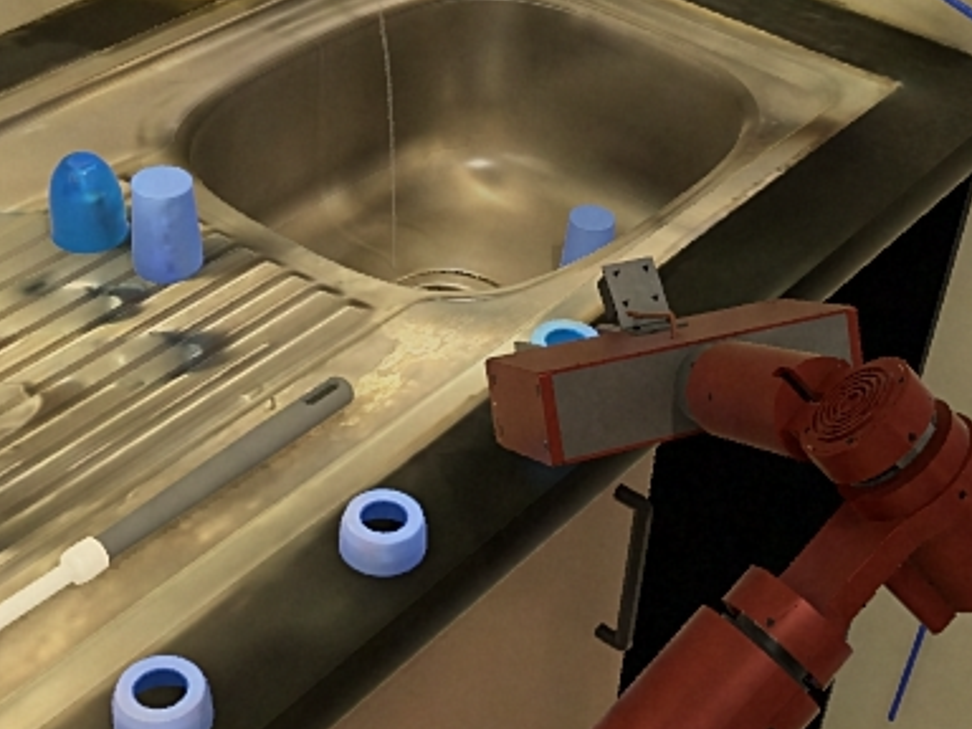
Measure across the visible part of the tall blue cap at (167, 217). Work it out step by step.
True size ≈ 7.0 cm
Opposite edges: (167, 167), (167, 282)
Size in the image = 282 - 167 = 115 px
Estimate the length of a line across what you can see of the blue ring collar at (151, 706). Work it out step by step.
True size ≈ 4.4 cm
Opposite edges: (111, 706), (211, 706)
Size in the image = 211 - 111 = 100 px
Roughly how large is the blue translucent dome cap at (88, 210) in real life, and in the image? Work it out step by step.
True size ≈ 6.2 cm
Opposite edges: (88, 151), (88, 252)
Size in the image = 252 - 151 = 101 px
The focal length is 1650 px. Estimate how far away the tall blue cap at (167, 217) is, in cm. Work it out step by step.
Depth = focal length * true size / size in the image = 1650 * 7.0 / 115 = 100.4 cm
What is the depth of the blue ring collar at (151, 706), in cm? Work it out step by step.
Depth = focal length * true size / size in the image = 1650 * 4.4 / 100 = 72.6 cm
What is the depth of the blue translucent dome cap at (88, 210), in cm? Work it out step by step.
Depth = focal length * true size / size in the image = 1650 * 6.2 / 101 = 101.3 cm
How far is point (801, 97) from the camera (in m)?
1.26
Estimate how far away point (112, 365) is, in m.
0.95
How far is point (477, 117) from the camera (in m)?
1.43
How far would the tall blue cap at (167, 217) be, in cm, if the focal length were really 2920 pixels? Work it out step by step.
Depth = focal length * true size / size in the image = 2920 * 7.0 / 115 = 177.7 cm
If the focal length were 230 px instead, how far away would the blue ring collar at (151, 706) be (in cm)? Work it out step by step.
Depth = focal length * true size / size in the image = 230 * 4.4 / 100 = 10.1 cm
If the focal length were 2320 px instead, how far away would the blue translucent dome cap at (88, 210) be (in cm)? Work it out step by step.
Depth = focal length * true size / size in the image = 2320 * 6.2 / 101 = 142.4 cm
